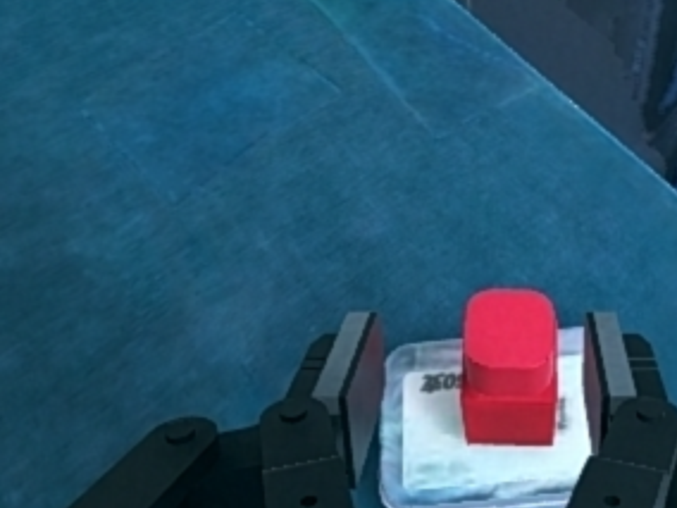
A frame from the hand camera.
The red block near (513, 387) is how far from pixel (494, 373)? No need to be exact. 0.01 meters.
Pixel (101, 435) is how far from pixel (261, 354)? No need to be exact. 0.07 meters.
Pixel (187, 428) is how far from pixel (77, 5)? No need to be exact. 0.42 meters.
Pixel (609, 172) is how far from pixel (589, 3)? No need to be exact. 0.18 meters.
How far is the red block near (513, 387) from me, looking through this camera? No need to be exact. 0.25 meters.
